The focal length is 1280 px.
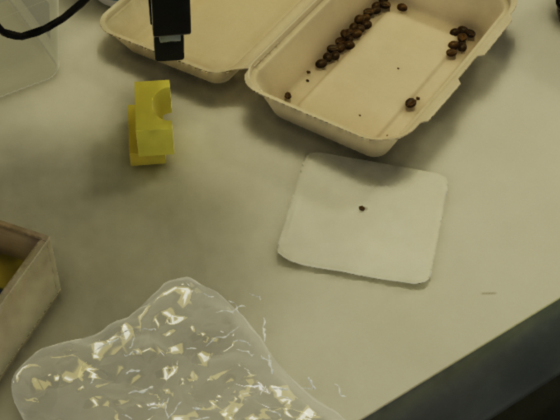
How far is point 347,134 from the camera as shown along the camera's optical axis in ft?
3.419

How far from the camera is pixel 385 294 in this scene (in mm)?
965

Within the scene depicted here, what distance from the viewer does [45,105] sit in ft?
3.637

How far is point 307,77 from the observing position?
3.711ft

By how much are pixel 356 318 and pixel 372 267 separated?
0.160 feet

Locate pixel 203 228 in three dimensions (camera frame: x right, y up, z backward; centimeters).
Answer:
(-6.0, -1.4, -101.1)

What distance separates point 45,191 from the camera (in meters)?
1.039

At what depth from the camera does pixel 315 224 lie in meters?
1.010

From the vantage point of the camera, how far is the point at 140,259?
989 mm

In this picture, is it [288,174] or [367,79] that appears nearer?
[288,174]

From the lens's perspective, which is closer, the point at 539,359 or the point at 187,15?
the point at 187,15

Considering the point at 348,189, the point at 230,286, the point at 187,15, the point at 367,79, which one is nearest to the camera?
the point at 187,15

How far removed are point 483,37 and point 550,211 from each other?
179 mm

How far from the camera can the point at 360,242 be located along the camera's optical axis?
3.273ft

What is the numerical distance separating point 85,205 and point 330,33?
0.284 metres

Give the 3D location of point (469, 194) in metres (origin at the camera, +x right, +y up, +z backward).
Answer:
(0.155, 0.013, -1.036)

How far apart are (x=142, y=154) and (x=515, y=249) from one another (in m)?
0.310
